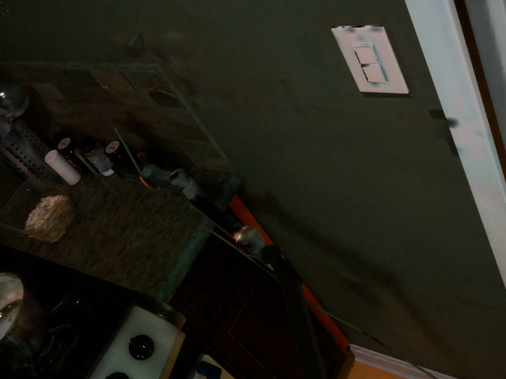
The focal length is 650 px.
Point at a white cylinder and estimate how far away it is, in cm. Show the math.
Pixel: (57, 166)
Endpoints: (48, 152), (77, 181)
Span in the image = √((77 - 48)² + (181 - 152)²) = 41 px
Actual span ≈ 9.6 cm
Depth = focal length × actual span / span in the image = 650 × 9.6 / 41 = 152.2 cm
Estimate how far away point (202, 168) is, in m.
1.39
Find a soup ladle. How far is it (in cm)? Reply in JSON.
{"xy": [1, 106], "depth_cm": 138.2}
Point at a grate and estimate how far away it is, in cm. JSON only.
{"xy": [54, 371], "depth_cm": 118.2}
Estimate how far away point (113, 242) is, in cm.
137.3
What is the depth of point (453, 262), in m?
1.21
